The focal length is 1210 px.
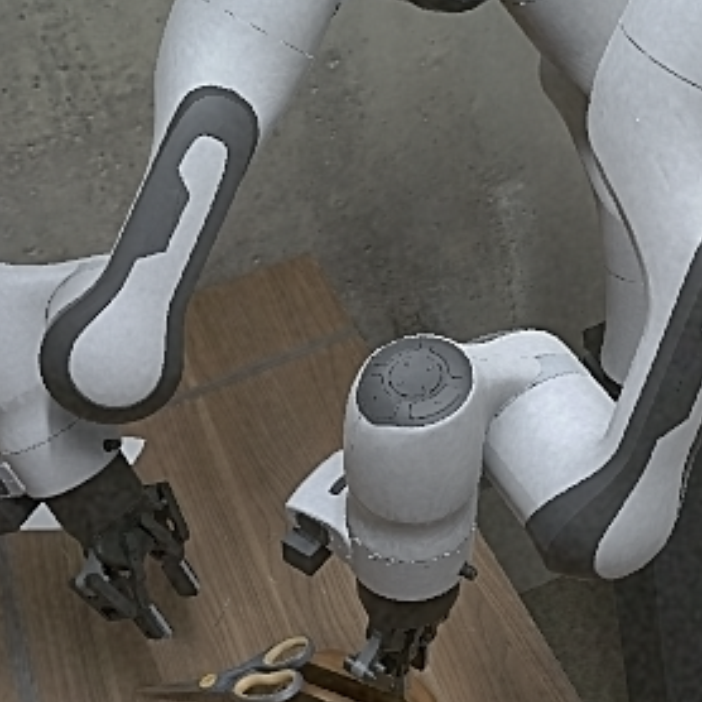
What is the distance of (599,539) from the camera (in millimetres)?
696

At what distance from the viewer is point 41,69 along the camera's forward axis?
1515 millimetres

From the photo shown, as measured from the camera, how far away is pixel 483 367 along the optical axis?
72.8cm

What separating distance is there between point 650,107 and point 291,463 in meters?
0.848

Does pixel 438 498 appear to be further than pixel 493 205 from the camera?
No

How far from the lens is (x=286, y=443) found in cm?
143.0

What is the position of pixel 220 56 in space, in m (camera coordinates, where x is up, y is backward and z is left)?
(0.211, -0.899, 0.091)

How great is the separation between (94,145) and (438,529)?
38.32 inches

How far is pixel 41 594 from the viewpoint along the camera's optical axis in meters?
1.327

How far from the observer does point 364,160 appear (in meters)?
1.699

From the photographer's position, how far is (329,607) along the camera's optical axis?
1.214 meters

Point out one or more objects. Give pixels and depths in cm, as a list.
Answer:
- grey scissors (268, 672): 111.4 cm

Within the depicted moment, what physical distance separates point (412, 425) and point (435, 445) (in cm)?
1.9

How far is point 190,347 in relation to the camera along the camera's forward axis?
64.14 inches

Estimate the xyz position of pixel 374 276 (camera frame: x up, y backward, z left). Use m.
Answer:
(0.109, -1.803, -0.038)

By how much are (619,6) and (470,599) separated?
0.574 m
